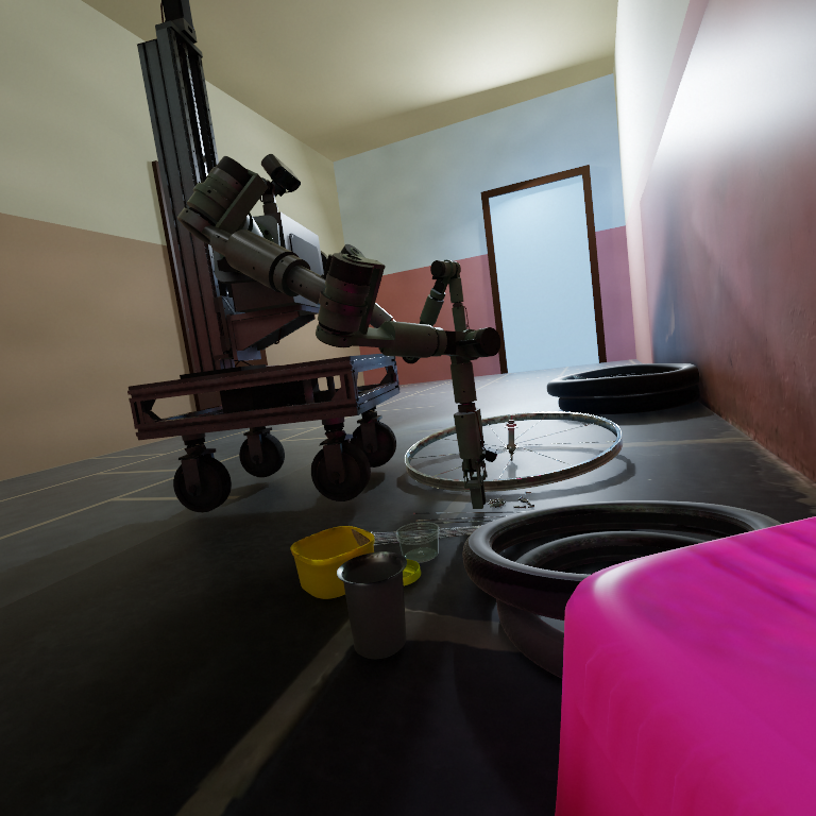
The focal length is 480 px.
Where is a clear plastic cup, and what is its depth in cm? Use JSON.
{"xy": [413, 540], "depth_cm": 82.0}
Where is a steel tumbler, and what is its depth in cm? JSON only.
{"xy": [377, 633], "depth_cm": 57.0}
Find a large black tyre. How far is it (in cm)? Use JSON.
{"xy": [500, 575], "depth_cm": 57.3}
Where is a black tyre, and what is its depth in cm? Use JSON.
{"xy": [675, 373], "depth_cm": 194.4}
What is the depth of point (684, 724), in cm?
14.8
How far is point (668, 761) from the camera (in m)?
0.146
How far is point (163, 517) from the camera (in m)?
1.344
